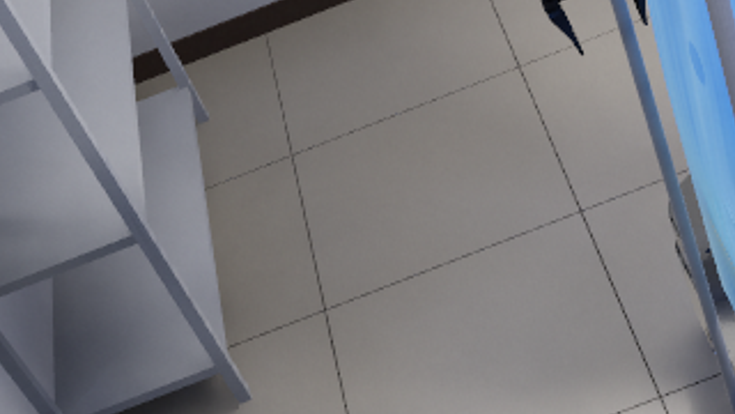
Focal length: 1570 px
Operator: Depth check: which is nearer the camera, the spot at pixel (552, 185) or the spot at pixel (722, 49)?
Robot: The spot at pixel (722, 49)
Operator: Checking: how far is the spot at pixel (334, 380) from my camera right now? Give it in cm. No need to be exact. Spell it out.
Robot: Three hundred forty-eight centimetres
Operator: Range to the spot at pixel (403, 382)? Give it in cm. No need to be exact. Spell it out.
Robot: Three hundred forty centimetres
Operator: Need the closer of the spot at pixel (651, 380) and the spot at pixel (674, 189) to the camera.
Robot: The spot at pixel (674, 189)
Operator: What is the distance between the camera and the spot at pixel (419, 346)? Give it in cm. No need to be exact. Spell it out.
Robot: Three hundred forty-six centimetres
